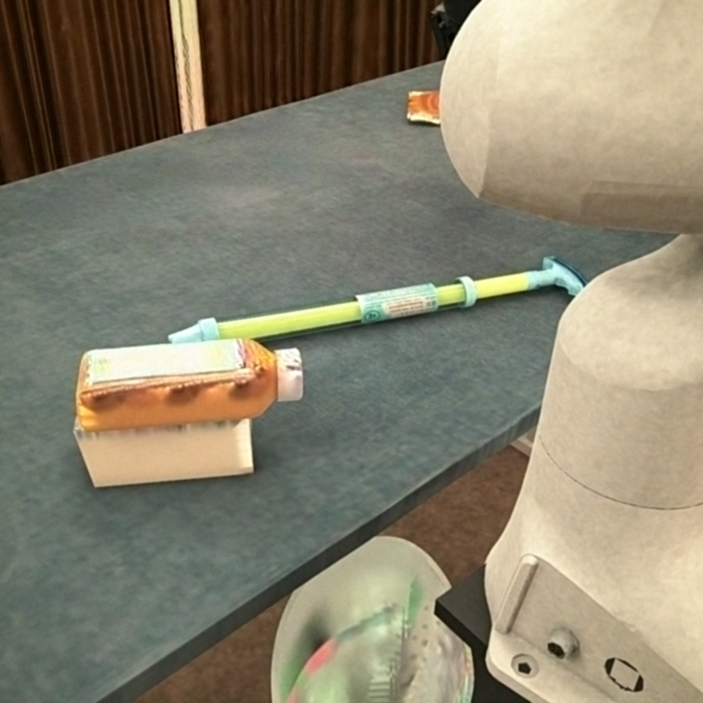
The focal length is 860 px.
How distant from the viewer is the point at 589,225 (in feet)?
1.275

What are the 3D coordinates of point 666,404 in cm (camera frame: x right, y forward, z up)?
(15.0, 41.1, -2.5)

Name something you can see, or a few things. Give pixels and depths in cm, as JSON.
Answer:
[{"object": "light green tube", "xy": [571, 277], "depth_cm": 88.4}, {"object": "orange bottle", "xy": [201, 393], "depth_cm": 60.8}]

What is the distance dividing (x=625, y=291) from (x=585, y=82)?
0.439 ft

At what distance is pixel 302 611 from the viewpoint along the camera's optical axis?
72.7 centimetres

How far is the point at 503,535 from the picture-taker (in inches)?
22.40

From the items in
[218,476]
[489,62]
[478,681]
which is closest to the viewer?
[489,62]

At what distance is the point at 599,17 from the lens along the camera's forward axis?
13.05 inches

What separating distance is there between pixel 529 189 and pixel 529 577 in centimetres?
24.1

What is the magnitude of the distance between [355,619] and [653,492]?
1.316 feet

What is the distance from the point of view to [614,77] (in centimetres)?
33.2

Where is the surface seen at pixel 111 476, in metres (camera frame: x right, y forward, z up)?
(-0.181, 0.651, -0.094)

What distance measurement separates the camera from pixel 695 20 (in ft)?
1.068

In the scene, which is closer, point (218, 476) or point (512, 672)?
point (512, 672)

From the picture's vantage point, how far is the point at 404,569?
77.8 cm

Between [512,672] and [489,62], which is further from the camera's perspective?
[512,672]

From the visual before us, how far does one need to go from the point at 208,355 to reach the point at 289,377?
61 mm

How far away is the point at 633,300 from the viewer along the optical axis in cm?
42.9
